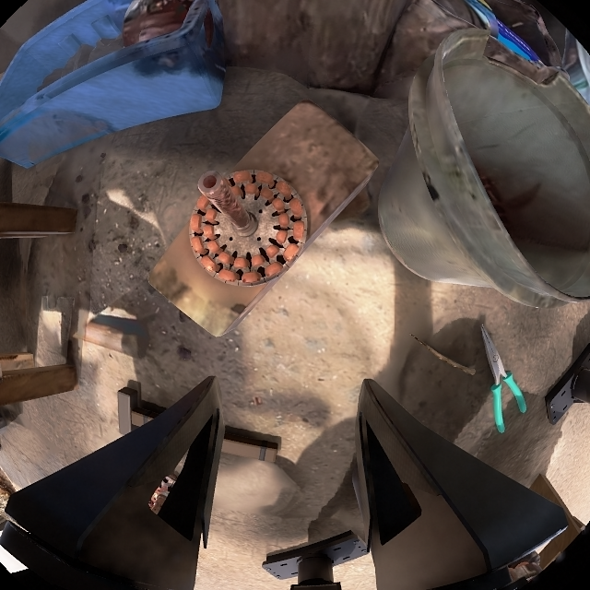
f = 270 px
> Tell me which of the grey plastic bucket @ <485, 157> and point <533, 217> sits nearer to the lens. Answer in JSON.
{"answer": "point <533, 217>"}
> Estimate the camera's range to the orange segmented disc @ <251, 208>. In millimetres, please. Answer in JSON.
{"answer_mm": 268}
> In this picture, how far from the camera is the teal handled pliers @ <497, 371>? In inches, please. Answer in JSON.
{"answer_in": 13.3}
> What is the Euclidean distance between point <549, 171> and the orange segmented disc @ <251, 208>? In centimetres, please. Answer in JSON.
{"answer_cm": 35.6}
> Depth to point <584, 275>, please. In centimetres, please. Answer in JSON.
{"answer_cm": 14.2}
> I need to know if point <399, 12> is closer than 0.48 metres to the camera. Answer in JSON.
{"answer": true}
